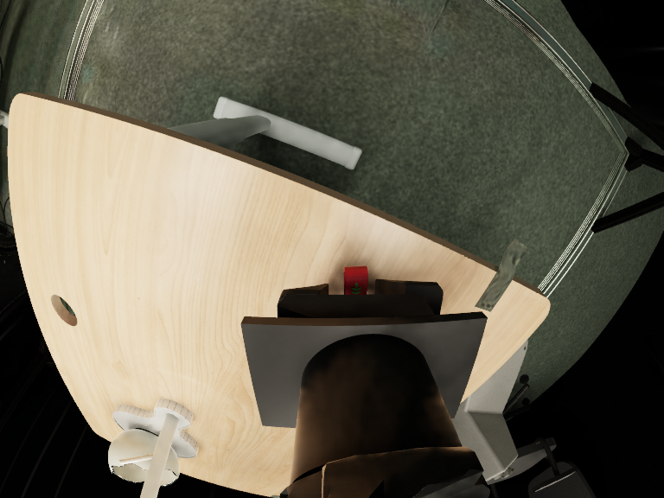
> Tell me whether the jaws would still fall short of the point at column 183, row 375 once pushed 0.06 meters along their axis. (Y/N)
N.
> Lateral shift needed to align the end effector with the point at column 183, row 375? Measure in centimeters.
Left by 18.5 centimeters.
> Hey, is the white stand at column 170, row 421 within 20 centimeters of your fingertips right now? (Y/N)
N.
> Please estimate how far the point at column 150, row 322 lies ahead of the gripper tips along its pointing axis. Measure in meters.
~0.011 meters.
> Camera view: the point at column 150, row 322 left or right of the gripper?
Left.
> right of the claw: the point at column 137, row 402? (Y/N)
N.
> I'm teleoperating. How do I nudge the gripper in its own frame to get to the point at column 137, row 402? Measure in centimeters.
Left by 31.3 centimeters, down by 22.8 centimeters and forward by 4.6 centimeters.
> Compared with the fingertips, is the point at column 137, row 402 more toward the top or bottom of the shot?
Bottom.
